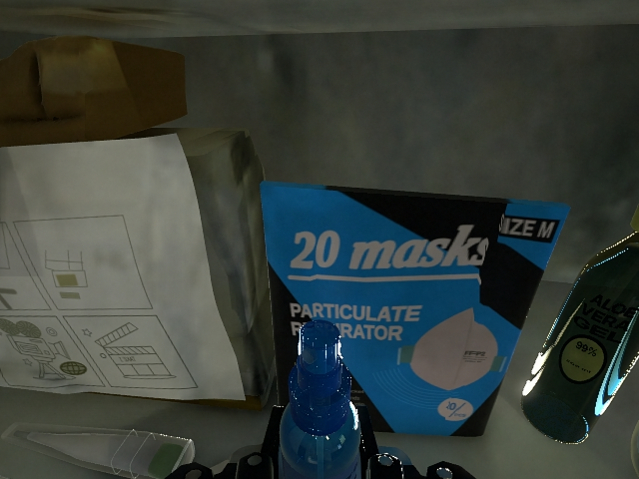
### The gripper needs to line up with the green bottle at 579,354; what side-to-side move does that take, in cm? Round it.
Right by 14 centimeters

### By how much should the gripper move forward to bring its tips level with the green bottle at 579,354, in cm? Round it.
Roughly 2 centimeters

